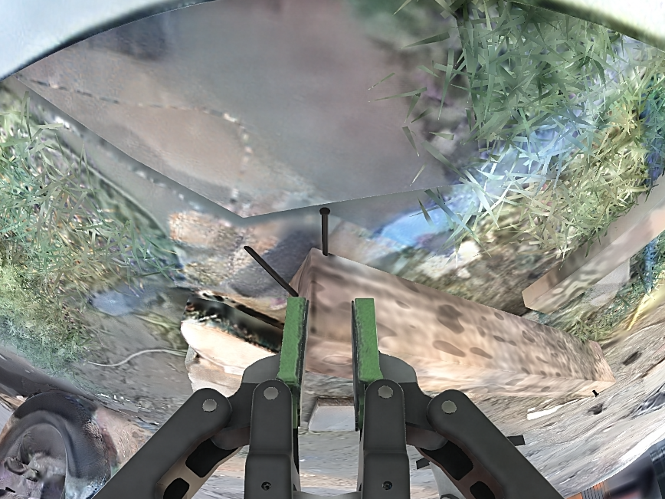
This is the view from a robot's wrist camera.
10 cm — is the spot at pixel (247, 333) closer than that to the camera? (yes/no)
no

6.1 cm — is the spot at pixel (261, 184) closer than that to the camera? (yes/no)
no

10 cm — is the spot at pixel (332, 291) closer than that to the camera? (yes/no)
no

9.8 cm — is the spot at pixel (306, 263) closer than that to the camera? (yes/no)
no

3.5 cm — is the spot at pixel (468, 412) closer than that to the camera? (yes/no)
no

